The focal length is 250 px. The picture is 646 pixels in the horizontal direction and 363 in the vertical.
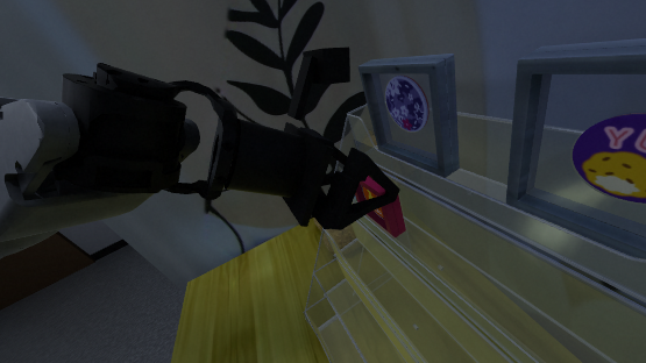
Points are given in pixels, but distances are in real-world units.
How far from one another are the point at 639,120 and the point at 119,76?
0.26 meters

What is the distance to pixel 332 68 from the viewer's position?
18.5 centimetres

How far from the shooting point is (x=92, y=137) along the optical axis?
140 millimetres

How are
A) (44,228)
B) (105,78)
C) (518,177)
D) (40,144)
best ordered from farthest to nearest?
1. (44,228)
2. (518,177)
3. (105,78)
4. (40,144)

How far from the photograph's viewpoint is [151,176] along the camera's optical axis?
0.16m

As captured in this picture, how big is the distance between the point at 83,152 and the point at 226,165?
0.07 m

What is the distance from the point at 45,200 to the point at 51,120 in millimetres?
65

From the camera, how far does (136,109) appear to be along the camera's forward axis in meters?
0.14

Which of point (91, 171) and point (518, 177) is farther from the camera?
point (518, 177)

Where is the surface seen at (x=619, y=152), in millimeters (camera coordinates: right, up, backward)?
(147, 14, -119)

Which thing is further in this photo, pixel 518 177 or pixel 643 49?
pixel 518 177

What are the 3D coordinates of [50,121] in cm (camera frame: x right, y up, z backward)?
(-13.3, 2.9, -12.4)

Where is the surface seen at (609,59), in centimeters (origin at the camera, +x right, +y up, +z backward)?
(12.1, 5.1, -10.3)

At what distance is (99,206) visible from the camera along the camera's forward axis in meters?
0.19

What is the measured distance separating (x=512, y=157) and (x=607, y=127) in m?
0.05

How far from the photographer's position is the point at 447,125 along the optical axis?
0.21m

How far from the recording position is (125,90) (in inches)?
5.73

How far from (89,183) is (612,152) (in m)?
0.28

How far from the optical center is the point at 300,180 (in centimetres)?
20.3

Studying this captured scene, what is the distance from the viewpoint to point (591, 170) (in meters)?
0.13

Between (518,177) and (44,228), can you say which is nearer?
(518,177)

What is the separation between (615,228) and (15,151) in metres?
0.33

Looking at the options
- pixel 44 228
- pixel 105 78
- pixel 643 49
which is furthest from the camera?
pixel 44 228
